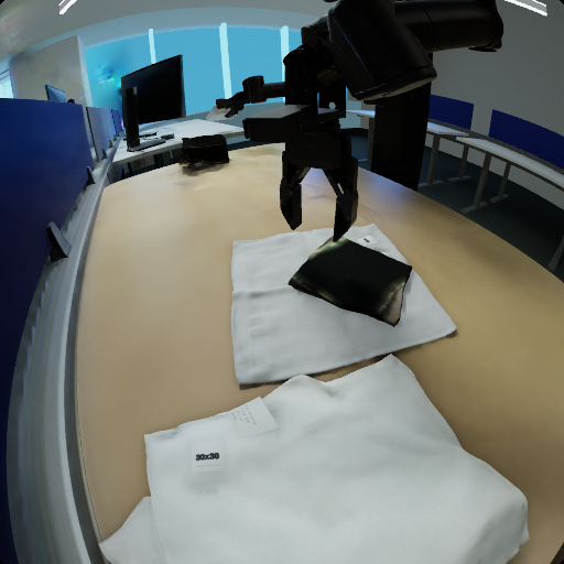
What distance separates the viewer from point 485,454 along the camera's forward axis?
7.74 inches

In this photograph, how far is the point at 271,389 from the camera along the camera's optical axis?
29.1 centimetres

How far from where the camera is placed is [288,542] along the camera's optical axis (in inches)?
5.41

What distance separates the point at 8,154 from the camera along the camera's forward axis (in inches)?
9.24

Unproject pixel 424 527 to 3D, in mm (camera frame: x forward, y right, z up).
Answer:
(119, 102, -176)

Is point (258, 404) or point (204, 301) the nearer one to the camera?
point (258, 404)

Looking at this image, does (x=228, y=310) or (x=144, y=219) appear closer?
(x=228, y=310)

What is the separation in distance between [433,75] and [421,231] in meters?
0.395

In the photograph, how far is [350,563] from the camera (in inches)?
4.41

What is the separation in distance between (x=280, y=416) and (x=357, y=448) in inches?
3.18

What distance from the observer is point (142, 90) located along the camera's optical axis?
1171 millimetres

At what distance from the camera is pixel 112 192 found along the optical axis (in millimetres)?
890

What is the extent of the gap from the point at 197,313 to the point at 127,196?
69.5cm

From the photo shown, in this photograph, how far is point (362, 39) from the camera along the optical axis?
194 millimetres

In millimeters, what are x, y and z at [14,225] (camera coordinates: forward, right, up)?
(259, -395, 84)

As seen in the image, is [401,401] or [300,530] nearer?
[300,530]

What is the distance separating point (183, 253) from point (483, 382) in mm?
544
